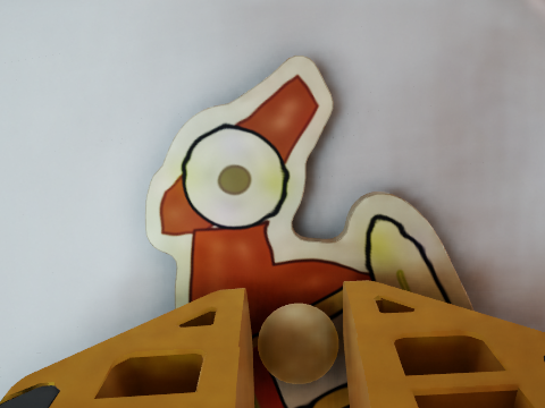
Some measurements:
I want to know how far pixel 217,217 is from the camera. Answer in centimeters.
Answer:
10.0 centimeters, roughly.
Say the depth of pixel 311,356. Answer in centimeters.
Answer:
Looks like 9.2 centimeters.
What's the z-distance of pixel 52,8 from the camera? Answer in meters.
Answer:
I'd say 0.101 meters.
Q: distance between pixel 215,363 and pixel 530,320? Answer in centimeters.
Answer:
Around 6.2 centimeters.
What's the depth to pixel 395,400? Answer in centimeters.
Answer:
It's 6.0 centimeters away.
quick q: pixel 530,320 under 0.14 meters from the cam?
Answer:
yes
